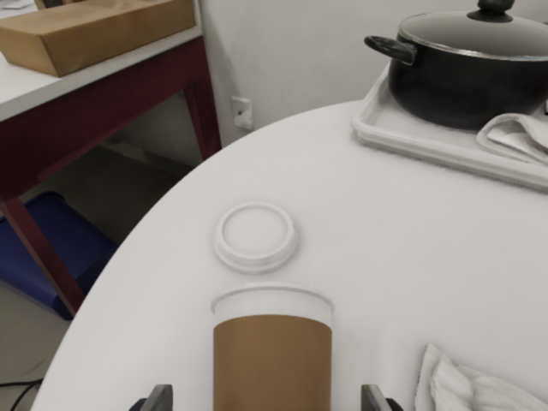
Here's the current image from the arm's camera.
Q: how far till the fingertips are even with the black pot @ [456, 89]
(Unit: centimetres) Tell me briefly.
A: Roughly 27.2 cm.
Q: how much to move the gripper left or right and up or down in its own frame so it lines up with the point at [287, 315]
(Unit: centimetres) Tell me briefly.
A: Move the gripper 1.1 cm right and 2.5 cm up.
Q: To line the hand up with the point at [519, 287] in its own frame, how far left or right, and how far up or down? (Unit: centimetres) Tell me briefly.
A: Shift 22.7 cm right and 1.1 cm up.
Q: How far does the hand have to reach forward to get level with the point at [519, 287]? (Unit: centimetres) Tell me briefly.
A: Roughly 12.4 cm ahead of the tips.
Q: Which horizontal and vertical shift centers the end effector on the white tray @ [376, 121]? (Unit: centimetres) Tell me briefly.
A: About 16.8 cm right and 21.4 cm up.
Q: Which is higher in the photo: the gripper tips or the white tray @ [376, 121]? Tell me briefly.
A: The white tray @ [376, 121] is higher in the photo.
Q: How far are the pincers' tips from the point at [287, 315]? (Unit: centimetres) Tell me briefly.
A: My estimate: 3.7 cm.
